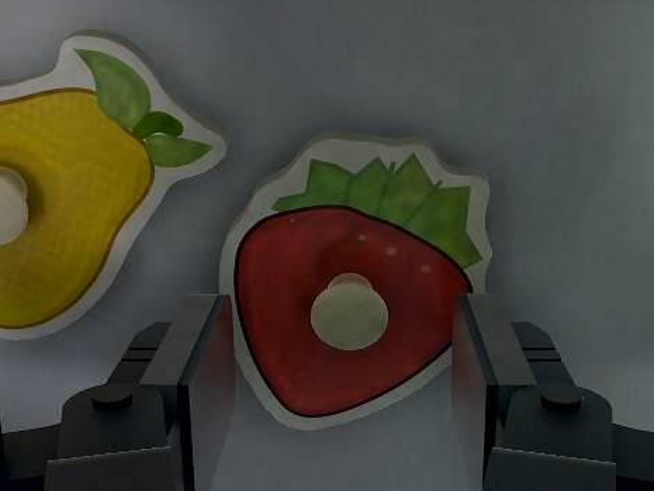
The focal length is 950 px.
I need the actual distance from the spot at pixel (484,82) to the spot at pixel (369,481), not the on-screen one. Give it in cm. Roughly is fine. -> The distance is about 9 centimetres.
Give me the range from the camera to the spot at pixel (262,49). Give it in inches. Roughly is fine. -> Close to 6 inches.
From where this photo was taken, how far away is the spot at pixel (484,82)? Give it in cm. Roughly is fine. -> 15 centimetres or so.
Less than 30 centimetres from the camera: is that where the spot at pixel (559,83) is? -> Yep.
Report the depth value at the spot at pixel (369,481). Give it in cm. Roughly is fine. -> Roughly 19 centimetres.
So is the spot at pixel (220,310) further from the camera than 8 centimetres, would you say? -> Yep.
